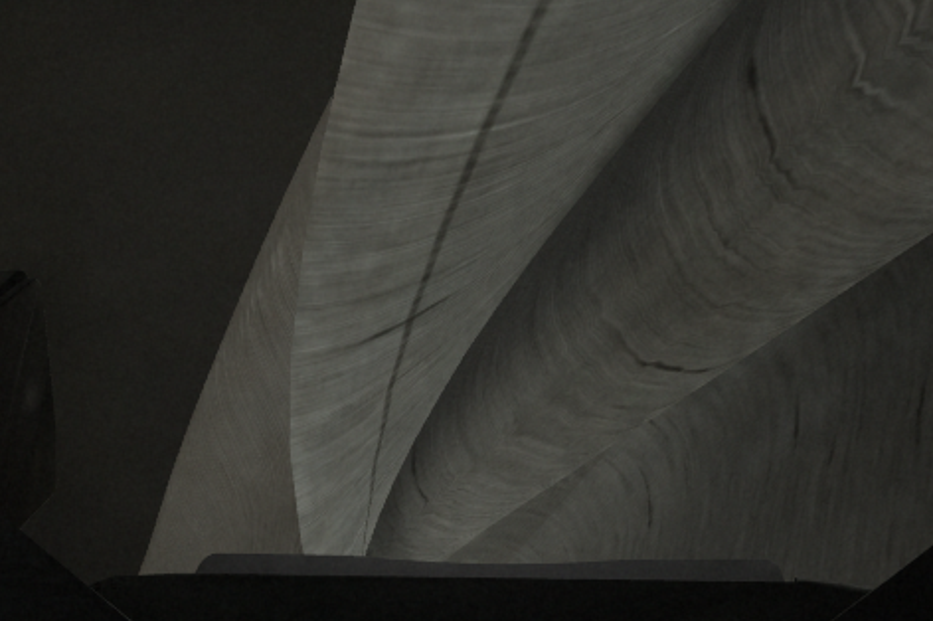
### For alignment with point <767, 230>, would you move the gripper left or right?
right

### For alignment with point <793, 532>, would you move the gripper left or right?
right

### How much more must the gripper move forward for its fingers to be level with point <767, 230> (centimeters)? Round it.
5

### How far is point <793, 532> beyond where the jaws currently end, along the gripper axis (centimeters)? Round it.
18

